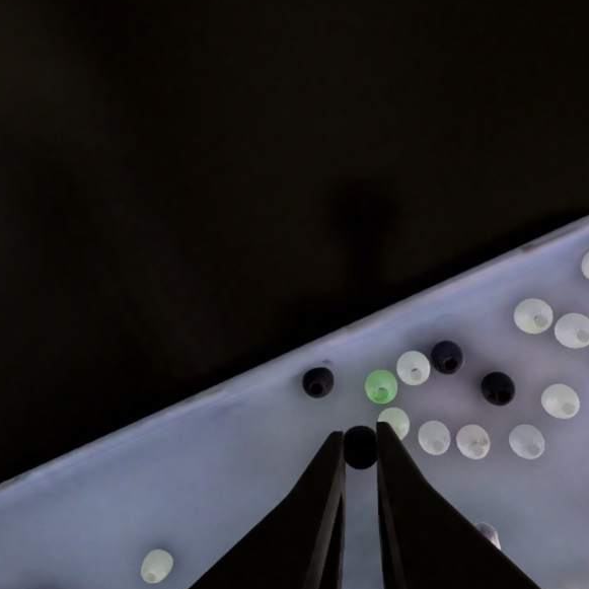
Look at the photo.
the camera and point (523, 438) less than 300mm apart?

Yes

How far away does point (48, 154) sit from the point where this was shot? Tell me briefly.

That's 147mm.

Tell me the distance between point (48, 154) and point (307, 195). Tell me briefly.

I'd say 79mm.

